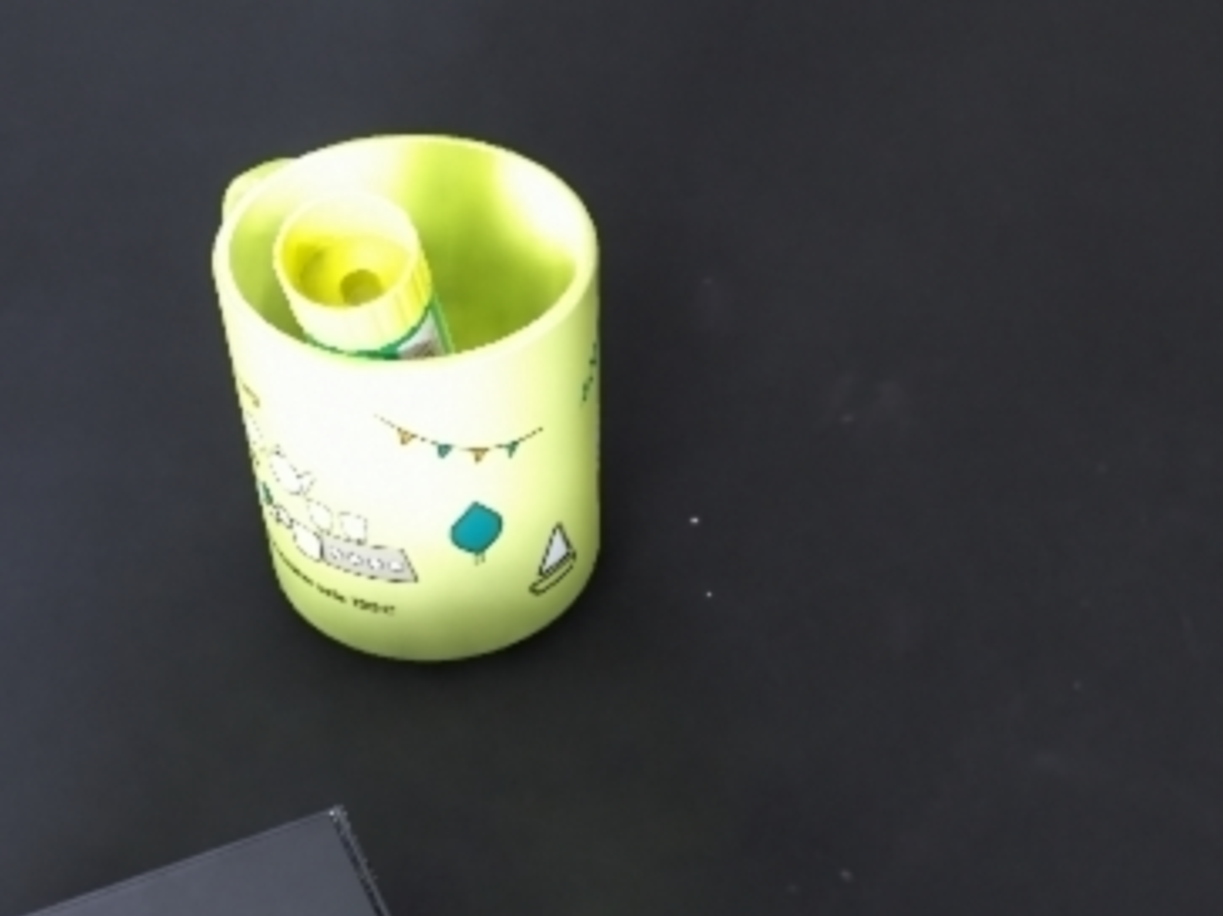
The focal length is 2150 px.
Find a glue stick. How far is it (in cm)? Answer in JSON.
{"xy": [368, 247], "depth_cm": 46.8}
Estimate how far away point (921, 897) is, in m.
0.496
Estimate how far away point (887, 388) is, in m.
0.608
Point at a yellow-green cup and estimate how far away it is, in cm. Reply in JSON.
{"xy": [385, 469], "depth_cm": 48.1}
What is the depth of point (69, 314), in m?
0.610
